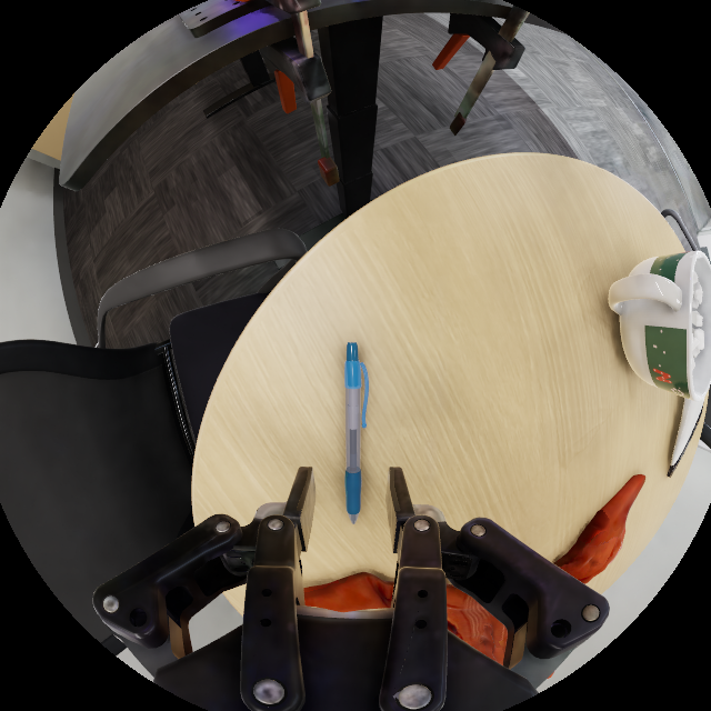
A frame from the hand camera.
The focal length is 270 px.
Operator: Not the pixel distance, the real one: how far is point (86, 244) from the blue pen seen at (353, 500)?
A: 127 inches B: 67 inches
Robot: B
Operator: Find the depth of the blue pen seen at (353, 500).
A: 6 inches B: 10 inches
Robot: A
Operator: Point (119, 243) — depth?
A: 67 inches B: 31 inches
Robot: B
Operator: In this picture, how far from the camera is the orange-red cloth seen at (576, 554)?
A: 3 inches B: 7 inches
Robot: B
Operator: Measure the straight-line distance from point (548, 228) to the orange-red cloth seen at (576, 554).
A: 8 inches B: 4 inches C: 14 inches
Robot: C
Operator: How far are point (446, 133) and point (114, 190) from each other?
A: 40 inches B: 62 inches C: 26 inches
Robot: B
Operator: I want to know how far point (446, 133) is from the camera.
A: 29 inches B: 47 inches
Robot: A
